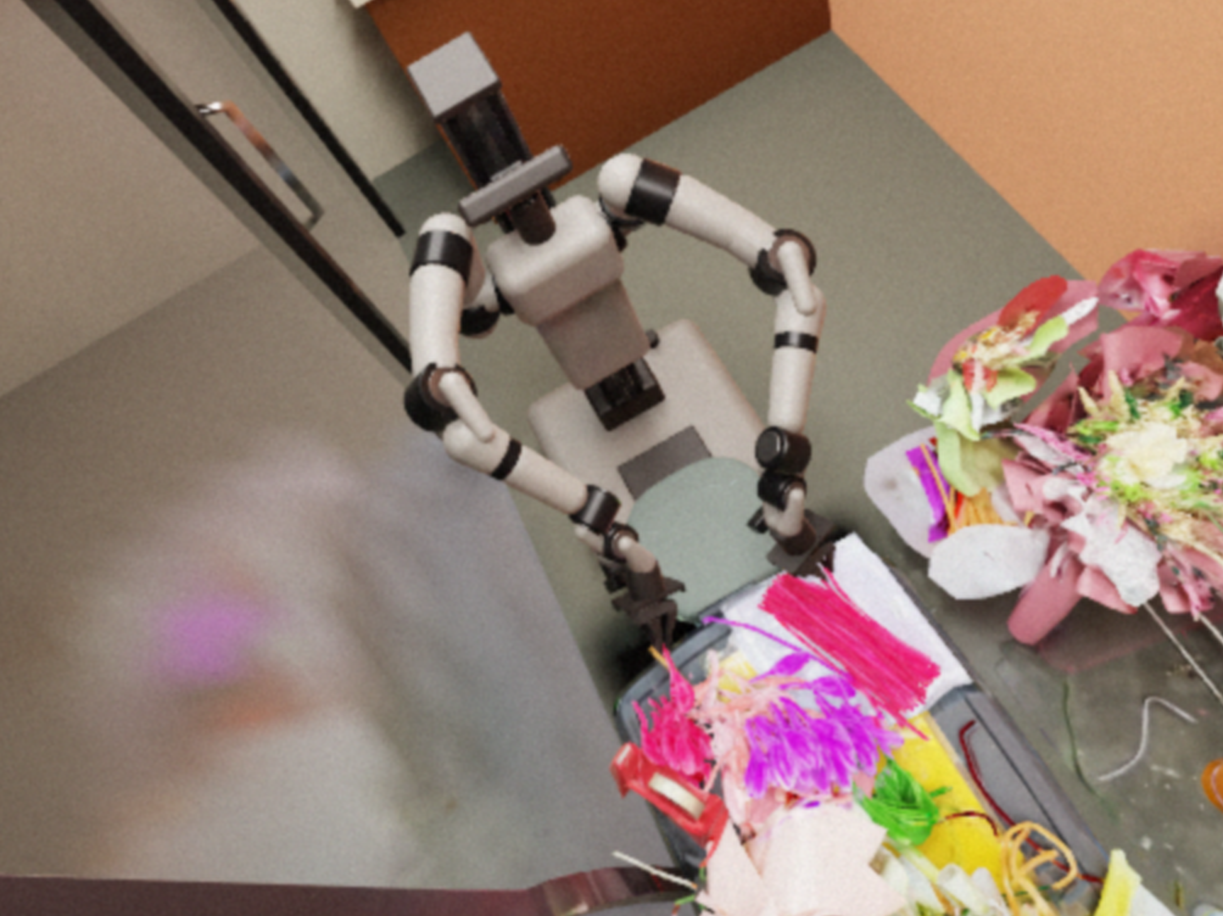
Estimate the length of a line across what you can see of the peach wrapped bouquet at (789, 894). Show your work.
Actual size ≈ 29.6 cm
Opposite edges: (694, 894), (905, 894)
Size in the image = 905 - 694 = 211 px
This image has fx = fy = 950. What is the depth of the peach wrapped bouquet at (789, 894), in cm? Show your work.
Distance = focal length * actual size / size in the image = 950 * 29.6 / 211 = 133.3 cm
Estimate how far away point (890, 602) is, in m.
1.541
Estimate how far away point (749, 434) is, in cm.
209.9
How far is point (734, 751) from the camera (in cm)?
141.6
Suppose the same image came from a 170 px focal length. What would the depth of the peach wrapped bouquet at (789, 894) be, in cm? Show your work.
Distance = focal length * actual size / size in the image = 170 * 29.6 / 211 = 23.8 cm
